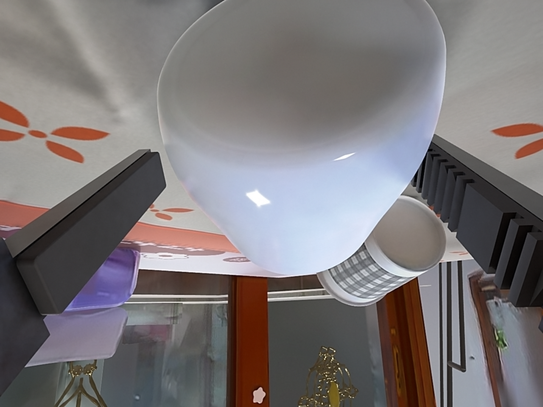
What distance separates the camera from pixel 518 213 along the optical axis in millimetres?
52

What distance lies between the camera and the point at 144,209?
88 mm

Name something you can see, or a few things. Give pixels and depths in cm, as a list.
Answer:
- white plastic cup (321,110): 5.7 cm

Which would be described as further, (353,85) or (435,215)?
(435,215)

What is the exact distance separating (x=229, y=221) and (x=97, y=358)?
40.2cm

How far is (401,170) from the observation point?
6.5cm

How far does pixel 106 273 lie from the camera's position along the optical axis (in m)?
0.387

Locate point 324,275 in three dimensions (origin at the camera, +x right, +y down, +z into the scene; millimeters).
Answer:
(44, 60, 277)

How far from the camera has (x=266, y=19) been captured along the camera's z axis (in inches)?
2.58

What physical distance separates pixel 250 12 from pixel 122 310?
1.383 ft

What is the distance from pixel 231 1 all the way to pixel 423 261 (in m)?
0.202

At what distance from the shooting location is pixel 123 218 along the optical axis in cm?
7.7

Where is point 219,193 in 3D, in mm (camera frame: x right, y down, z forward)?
(-10, -2, 64)

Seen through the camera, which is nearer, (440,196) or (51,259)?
(51,259)

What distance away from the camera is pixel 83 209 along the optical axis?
0.212 feet

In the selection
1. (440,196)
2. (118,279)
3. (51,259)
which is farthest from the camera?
(118,279)

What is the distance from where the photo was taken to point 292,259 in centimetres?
10.6

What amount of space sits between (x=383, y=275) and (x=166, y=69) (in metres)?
0.199
